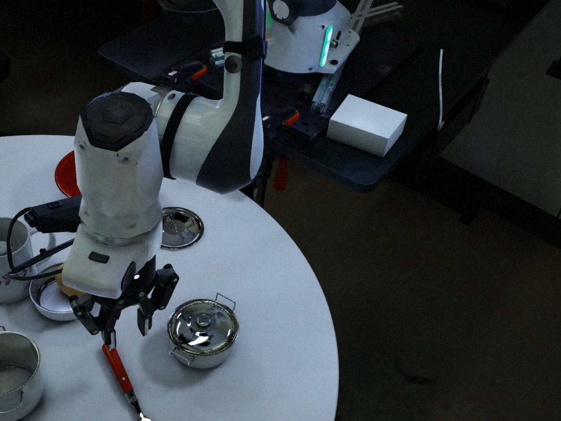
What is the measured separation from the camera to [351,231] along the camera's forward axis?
2.286 m

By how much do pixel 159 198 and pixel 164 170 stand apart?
3.2 centimetres

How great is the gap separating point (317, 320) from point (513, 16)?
996 mm

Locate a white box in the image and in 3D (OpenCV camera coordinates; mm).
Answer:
(371, 121), at (153, -151, 1189)

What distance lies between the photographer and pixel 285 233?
3.898 feet

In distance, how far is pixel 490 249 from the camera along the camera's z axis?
7.555 ft

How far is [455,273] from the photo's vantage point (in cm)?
220.1

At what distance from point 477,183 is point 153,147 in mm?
1916

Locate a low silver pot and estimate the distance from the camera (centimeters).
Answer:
[195, 363], 96.0 centimeters

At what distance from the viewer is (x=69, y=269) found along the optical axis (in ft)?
2.388

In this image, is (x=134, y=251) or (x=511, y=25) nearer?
(x=134, y=251)

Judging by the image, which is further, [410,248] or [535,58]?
[410,248]

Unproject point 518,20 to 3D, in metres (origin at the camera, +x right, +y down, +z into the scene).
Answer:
(0.555, -0.442, 1.643)

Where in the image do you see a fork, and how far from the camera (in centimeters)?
(120, 370), 94.1 centimeters

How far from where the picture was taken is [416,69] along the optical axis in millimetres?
1418

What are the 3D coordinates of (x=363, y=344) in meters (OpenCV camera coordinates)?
(0.232, 0.373, 1.957)

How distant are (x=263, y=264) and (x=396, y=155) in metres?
0.295

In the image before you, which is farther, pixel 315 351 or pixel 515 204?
pixel 515 204

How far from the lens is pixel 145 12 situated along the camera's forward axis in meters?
1.968

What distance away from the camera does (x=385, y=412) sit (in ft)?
5.925
